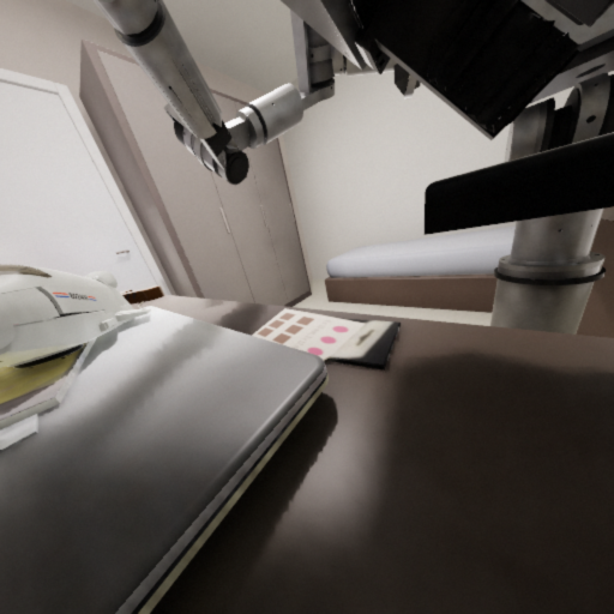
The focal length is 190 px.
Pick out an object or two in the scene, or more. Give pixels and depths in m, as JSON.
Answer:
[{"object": "white paper", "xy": [12, 434], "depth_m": 0.090}]

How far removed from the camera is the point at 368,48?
3.96 inches

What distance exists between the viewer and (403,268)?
1.755 metres

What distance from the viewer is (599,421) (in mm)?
68

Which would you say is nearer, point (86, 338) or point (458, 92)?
point (458, 92)

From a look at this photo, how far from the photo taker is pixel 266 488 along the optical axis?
71 mm

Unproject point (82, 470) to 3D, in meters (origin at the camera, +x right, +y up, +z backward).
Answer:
(-0.078, -0.057, -0.067)

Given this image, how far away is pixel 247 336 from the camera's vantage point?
136 mm

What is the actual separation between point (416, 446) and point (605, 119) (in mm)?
534

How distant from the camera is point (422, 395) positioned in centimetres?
9.2

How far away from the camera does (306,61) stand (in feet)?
1.288

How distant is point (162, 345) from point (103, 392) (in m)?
0.047

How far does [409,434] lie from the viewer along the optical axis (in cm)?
7.7

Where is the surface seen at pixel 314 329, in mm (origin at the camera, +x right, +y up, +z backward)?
(7, -19, -167)

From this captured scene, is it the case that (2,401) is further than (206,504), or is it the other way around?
(2,401)

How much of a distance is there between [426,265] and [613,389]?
184.0cm

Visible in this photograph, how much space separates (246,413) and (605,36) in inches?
22.79

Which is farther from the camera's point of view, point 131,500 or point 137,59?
point 137,59
